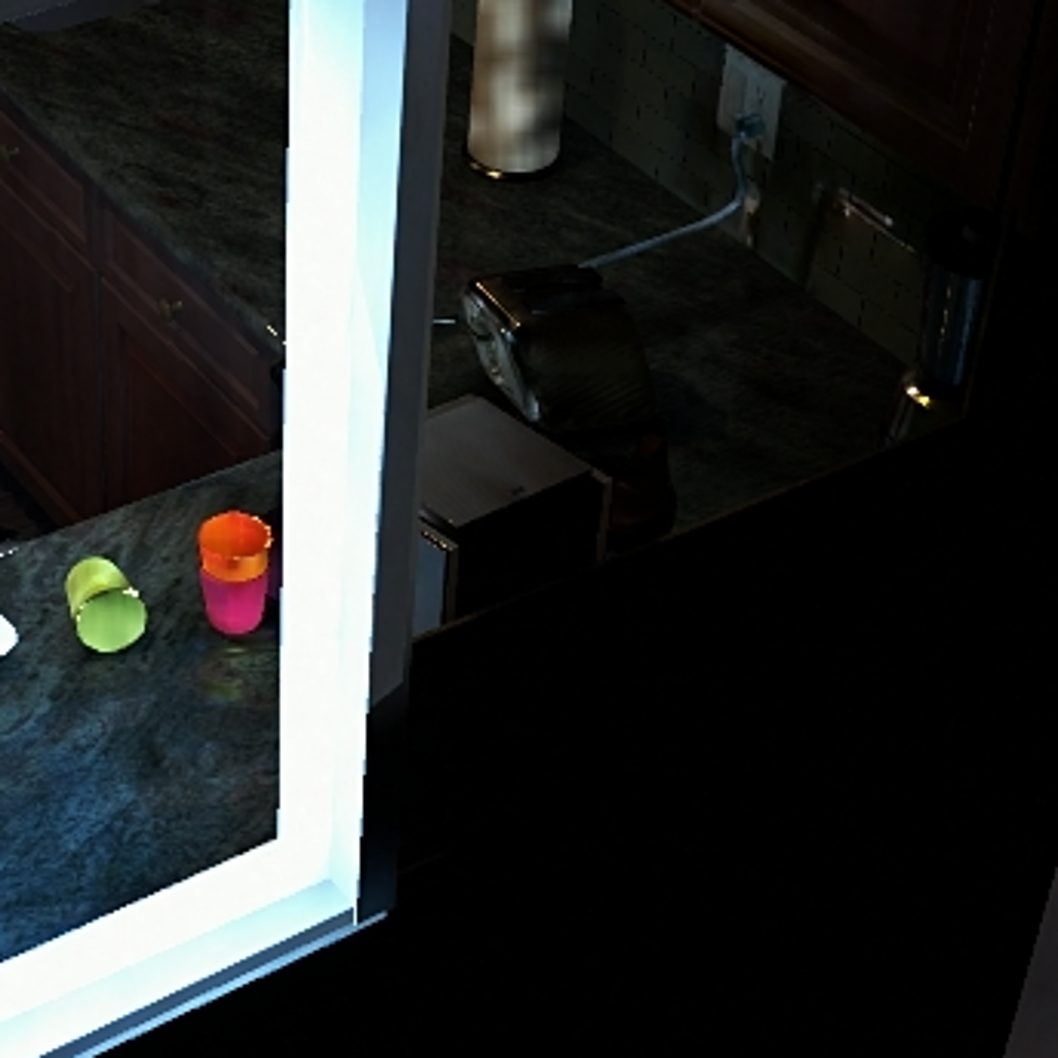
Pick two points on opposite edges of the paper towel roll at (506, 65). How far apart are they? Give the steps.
True size ~ 11.9 cm
Edge pixels: (473, 63), (565, 69)
Size in pixels = sqrt((565 - 473)**2 + (69 - 63)**2) = 92 px
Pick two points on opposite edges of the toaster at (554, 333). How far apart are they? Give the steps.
True size ~ 20.6 cm
Edge pixels: (538, 268), (581, 439)
Size in pixels = sqrt((581 - 538)**2 + (439 - 268)**2) = 176 px
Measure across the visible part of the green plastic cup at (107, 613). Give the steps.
True size ~ 10.1 cm
Edge pixels: (82, 563), (125, 648)
Size in pixels = sqrt((125 - 82)**2 + (648 - 563)**2) = 95 px
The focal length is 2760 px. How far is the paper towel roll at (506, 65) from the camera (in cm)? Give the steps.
Depth = focal length * true size / size in pixels = 2760 * 11.9 / 92 = 357.0 cm
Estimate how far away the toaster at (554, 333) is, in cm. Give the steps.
Depth = focal length * true size / size in pixels = 2760 * 20.6 / 176 = 323.0 cm
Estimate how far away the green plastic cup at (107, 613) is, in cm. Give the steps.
Depth = focal length * true size / size in pixels = 2760 * 10.1 / 95 = 293.4 cm
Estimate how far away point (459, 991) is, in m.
2.862
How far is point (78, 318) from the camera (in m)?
3.961
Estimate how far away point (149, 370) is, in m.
3.797
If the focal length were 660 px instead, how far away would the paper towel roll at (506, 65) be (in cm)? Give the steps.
Depth = focal length * true size / size in pixels = 660 * 11.9 / 92 = 85.4 cm
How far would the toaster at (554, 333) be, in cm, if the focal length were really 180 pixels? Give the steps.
Depth = focal length * true size / size in pixels = 180 * 20.6 / 176 = 21.1 cm
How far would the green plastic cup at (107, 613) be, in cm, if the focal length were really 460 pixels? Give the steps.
Depth = focal length * true size / size in pixels = 460 * 10.1 / 95 = 48.9 cm
